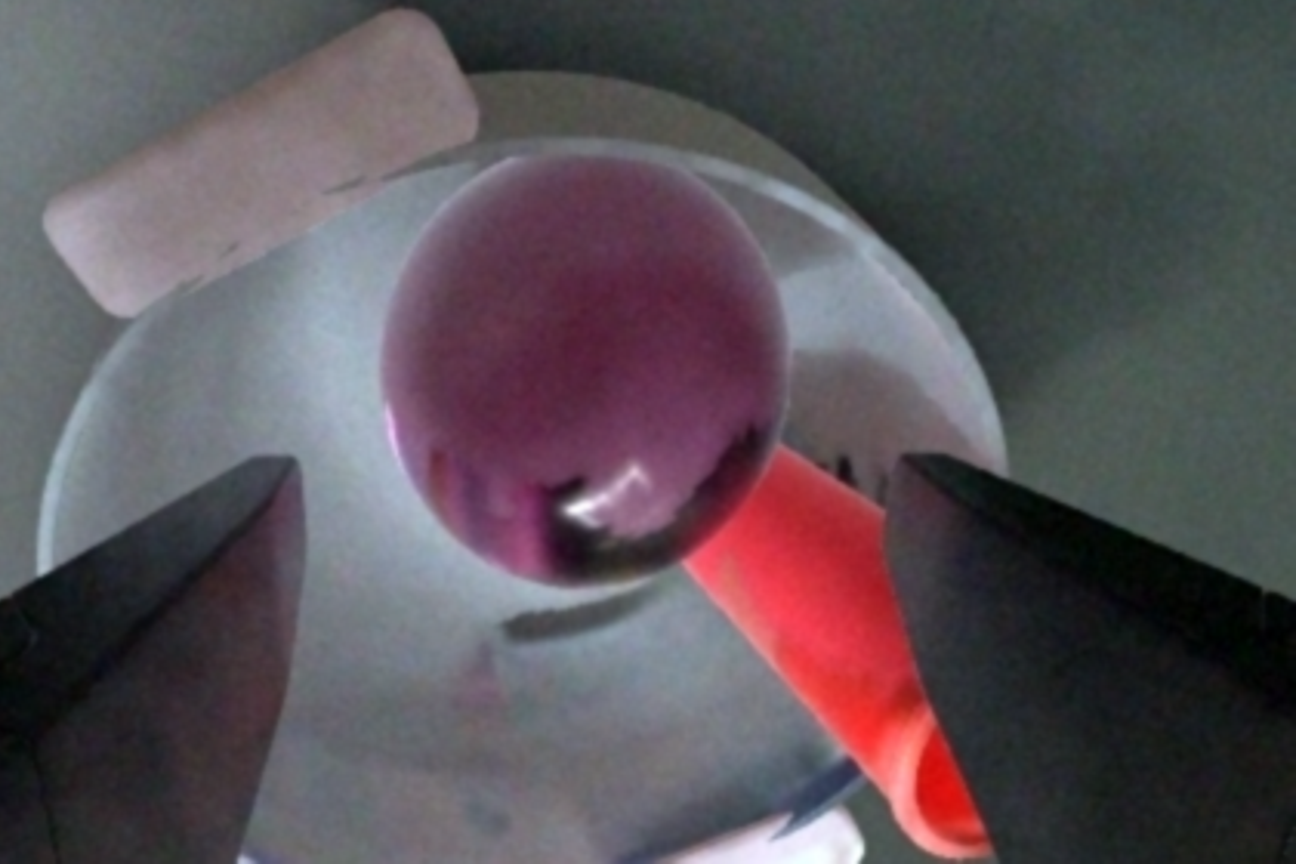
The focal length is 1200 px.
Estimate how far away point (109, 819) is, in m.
0.067
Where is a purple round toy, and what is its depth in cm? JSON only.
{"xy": [510, 331], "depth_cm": 11.7}
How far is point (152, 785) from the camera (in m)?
0.073
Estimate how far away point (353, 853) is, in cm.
17.8
